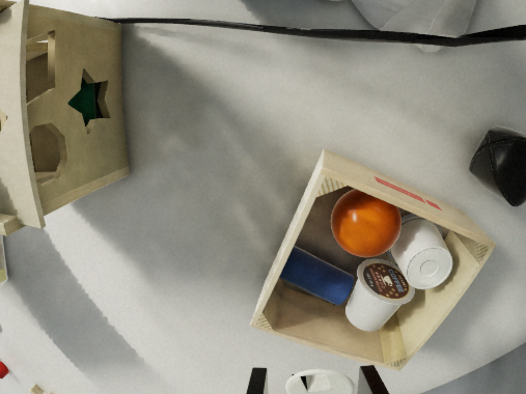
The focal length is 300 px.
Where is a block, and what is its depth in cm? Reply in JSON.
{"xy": [331, 289], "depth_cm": 22.5}
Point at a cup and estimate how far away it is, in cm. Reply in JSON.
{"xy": [390, 286], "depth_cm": 21.4}
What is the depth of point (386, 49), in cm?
19.9
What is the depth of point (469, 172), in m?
0.217
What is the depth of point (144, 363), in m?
0.339
